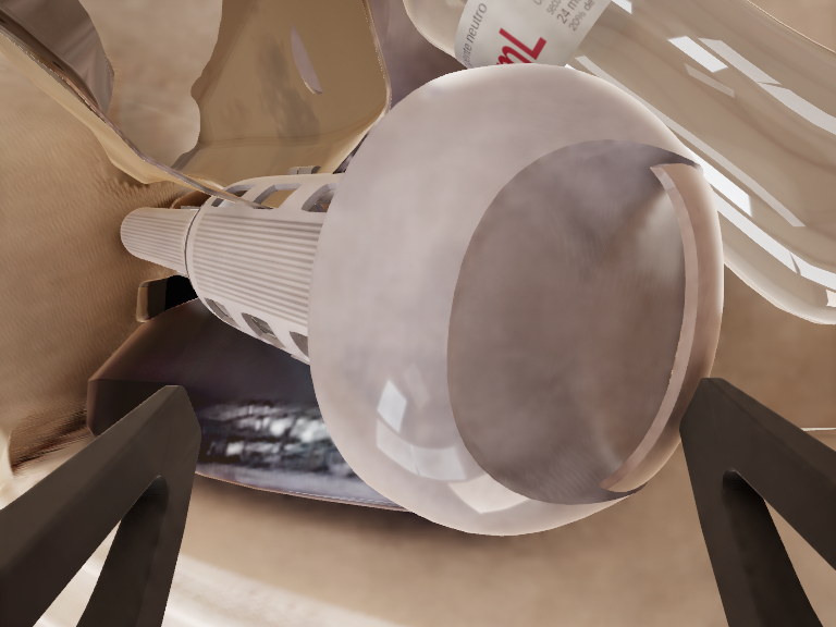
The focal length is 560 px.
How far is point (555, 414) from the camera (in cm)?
11.4
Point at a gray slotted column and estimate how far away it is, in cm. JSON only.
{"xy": [459, 291], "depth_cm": 8.9}
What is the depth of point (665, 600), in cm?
13.3
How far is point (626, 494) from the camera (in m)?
0.111
